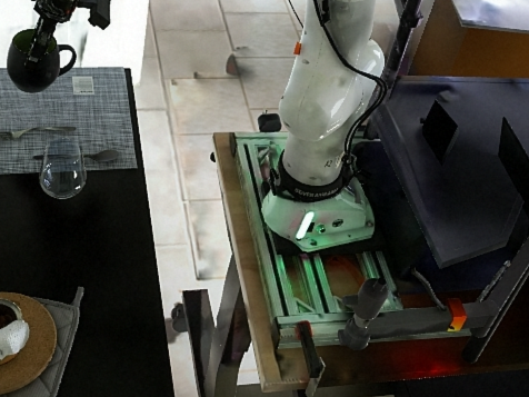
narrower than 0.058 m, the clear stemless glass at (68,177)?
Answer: No.
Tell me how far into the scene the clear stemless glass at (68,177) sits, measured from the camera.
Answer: 1.53 m.
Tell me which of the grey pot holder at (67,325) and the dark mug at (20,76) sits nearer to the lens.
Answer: The grey pot holder.
